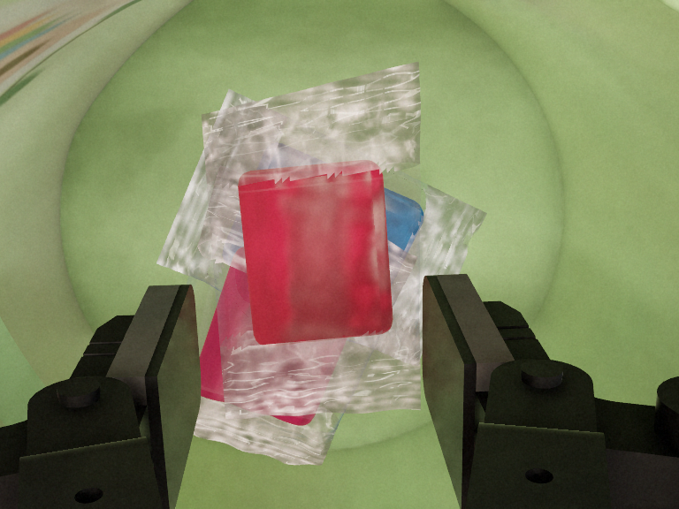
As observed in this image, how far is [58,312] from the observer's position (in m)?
0.211

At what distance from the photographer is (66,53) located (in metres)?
0.149

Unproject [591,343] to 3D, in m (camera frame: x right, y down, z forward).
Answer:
(0.053, 0.019, 0.202)

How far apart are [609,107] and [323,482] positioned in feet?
0.371

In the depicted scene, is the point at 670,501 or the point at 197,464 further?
the point at 197,464

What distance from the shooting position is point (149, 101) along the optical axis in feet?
0.693

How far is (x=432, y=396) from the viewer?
0.151 metres

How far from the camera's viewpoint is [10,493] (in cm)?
10.7

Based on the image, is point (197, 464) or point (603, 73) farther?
point (197, 464)

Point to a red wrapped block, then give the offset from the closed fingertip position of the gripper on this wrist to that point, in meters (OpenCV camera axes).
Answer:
(325,178), offset (0.002, -0.030, 0.038)

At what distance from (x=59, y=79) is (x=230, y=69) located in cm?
5.4

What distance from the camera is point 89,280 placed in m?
0.223

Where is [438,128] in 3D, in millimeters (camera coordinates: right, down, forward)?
(22, -28, 216)

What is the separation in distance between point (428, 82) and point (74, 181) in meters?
0.083

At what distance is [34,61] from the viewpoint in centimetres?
13.4

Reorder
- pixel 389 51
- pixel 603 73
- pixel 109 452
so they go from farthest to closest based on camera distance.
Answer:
pixel 389 51
pixel 603 73
pixel 109 452

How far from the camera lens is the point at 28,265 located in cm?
19.6

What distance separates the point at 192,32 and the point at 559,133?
83 millimetres
